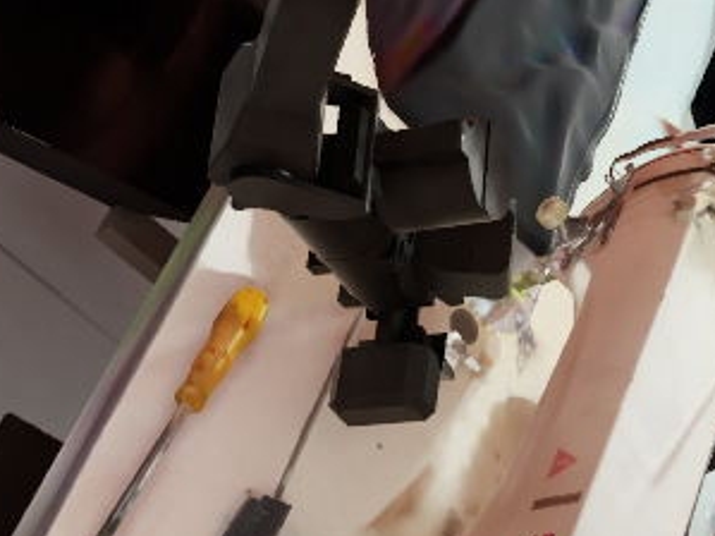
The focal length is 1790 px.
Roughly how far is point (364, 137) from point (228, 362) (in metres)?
0.163

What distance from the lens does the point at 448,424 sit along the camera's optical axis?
1166mm

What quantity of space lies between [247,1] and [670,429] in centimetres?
106.3

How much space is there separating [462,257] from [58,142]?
84.0 centimetres

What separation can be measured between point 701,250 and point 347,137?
0.220 metres

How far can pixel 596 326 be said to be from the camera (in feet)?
3.366

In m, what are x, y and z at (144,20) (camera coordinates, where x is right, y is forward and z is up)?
(-0.205, 1.786, 0.240)

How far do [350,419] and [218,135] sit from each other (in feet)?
0.685

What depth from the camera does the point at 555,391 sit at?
101.0 cm

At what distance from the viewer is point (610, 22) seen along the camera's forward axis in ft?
4.493

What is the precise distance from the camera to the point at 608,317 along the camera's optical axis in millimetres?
1024

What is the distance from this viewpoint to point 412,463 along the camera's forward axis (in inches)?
44.74

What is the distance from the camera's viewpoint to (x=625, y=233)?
3.514 ft

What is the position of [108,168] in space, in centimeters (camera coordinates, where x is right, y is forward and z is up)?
(-24.4, 182.6, 9.8)

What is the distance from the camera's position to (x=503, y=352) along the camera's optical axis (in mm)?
1218

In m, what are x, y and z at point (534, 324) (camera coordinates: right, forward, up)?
(0.123, 1.247, -0.039)

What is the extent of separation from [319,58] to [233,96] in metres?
0.086

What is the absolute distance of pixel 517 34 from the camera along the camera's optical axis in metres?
1.281
